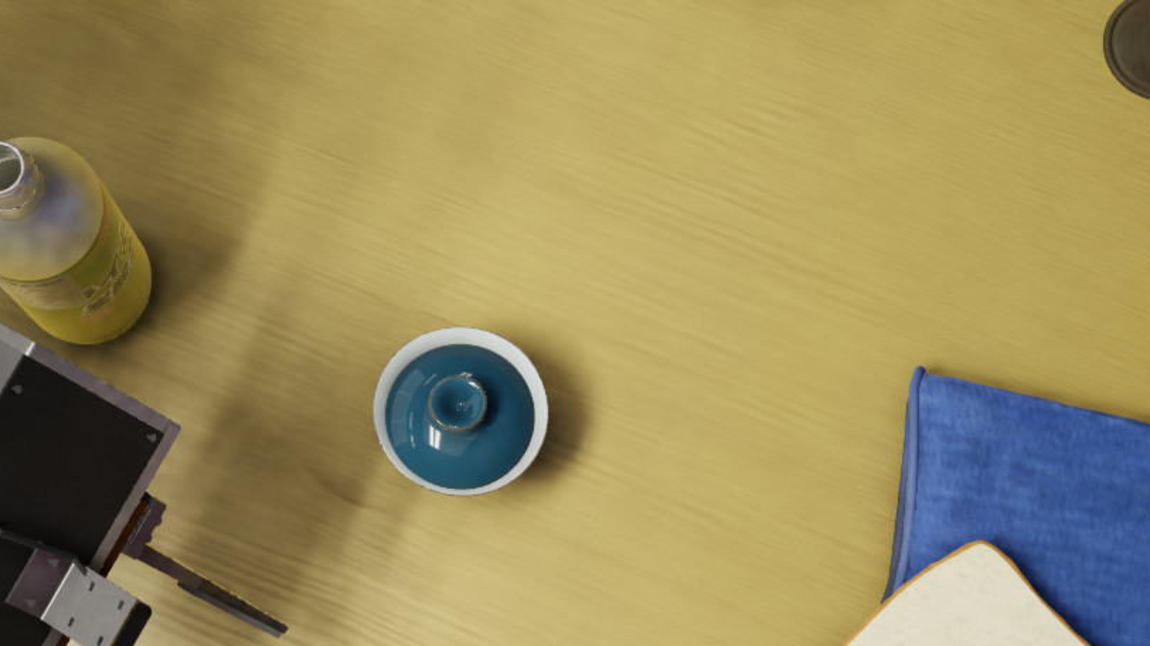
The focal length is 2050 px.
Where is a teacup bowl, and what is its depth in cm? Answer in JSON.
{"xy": [411, 349], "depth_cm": 98.2}
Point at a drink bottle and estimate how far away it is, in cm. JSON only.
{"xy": [55, 254], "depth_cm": 89.1}
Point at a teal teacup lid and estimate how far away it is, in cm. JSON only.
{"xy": [452, 428], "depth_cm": 94.8}
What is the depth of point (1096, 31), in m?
1.047
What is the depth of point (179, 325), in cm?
103.6
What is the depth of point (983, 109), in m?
1.042
